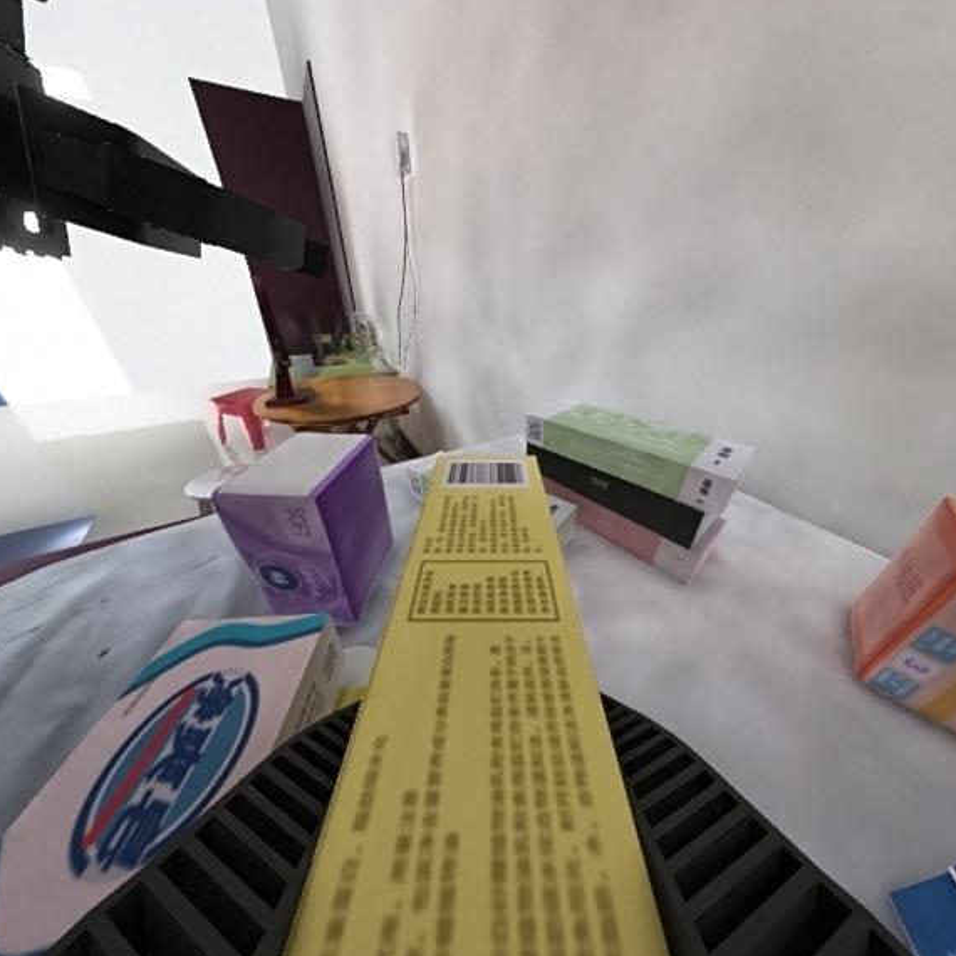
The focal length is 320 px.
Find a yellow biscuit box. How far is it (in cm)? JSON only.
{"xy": [495, 856], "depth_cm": 4.0}
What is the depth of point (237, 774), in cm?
9.2
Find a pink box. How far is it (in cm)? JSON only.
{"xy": [653, 552], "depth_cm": 28.4}
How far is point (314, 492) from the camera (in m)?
0.19
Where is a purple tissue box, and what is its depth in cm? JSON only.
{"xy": [302, 485], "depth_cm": 19.0}
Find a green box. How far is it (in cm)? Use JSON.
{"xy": [681, 465], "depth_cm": 24.2}
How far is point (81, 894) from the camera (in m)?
0.07
